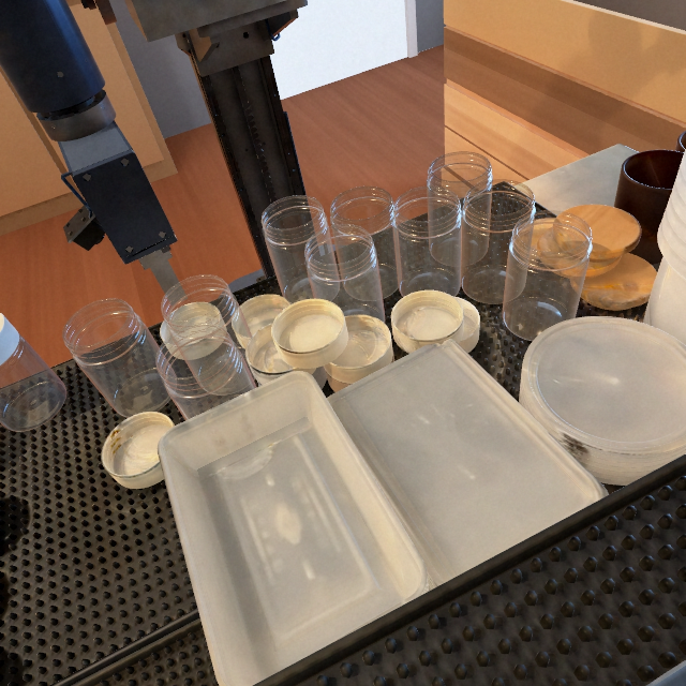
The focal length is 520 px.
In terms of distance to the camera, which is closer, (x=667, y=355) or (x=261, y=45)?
(x=667, y=355)

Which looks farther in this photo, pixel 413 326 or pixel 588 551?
pixel 413 326

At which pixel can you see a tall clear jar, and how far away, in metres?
[432, 244], 0.447 metres

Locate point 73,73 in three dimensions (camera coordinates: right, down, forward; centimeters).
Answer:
(-17.8, -17.8, 34.4)

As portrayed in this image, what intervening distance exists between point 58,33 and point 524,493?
16.37 inches

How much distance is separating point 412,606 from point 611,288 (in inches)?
14.91

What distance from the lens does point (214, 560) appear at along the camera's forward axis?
335 millimetres

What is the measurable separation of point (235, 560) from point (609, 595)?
241 mm

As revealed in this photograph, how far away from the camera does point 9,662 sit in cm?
34.7

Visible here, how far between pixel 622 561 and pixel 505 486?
0.499ft

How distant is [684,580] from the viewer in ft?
0.583

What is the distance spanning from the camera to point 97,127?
0.371m

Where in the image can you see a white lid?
(310, 329)

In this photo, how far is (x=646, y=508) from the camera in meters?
0.195

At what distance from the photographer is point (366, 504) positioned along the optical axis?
1.120 ft

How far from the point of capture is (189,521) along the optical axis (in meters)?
0.337

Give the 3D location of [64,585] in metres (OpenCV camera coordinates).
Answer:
(-0.202, 0.176, 0.377)

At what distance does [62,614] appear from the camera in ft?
1.192
